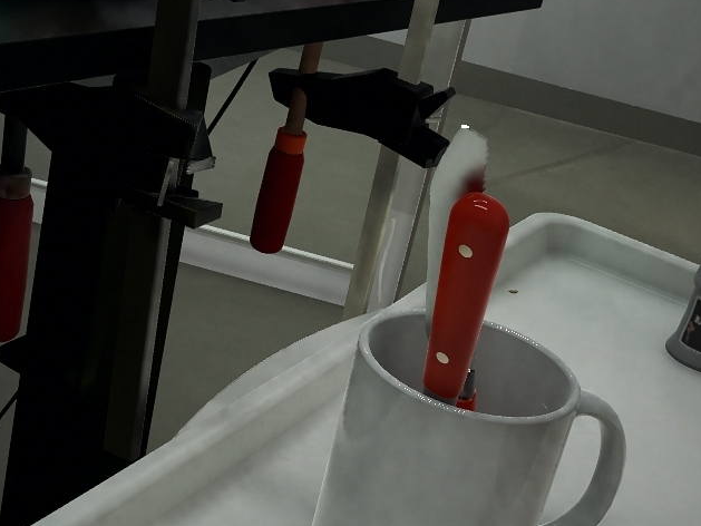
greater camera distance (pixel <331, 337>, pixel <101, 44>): pixel <331, 337>
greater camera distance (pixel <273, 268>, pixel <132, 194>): pixel <273, 268>
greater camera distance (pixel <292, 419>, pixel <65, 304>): pixel <65, 304>
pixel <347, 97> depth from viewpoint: 738mm
